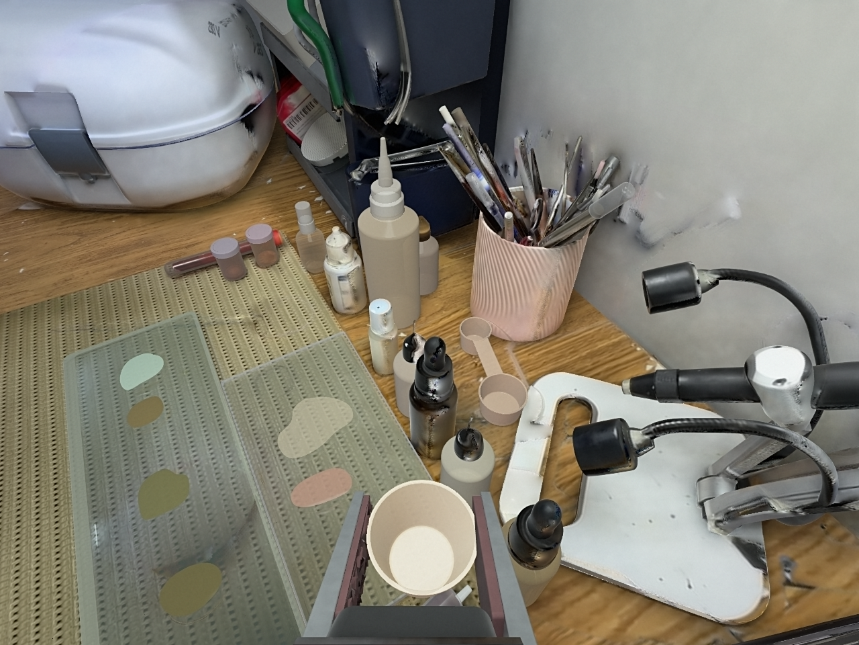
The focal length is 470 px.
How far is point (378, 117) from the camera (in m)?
0.368
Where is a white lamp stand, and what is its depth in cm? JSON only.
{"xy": [649, 534], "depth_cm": 27.1}
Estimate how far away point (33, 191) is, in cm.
47.2
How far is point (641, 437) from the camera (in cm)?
19.7
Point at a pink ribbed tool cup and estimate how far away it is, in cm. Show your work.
Location: (511, 294)
Edges: (472, 272), (573, 286)
Span in pixels = √((573 - 472)² + (286 - 272)²) = 102 px
True span ≈ 7.7 cm
Distance from the camera = focal length · true span / span in pixels = 470 · 7.7 / 102 = 35.5 cm
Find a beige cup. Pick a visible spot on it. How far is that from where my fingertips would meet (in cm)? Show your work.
Where the fingertips would meet: at (422, 518), depth ≈ 17.1 cm
Beige cup: at (415, 540), depth ≈ 18.3 cm
Forward = object depth - fingertip depth = 18.3 - 17.1 = 1.2 cm
Right of the fingertips ≈ -0.3 cm
Down from the fingertips ≈ 1.3 cm
Distance = √(forward² + right² + down²) = √(1.2² + (-0.3)² + 1.3²) = 1.8 cm
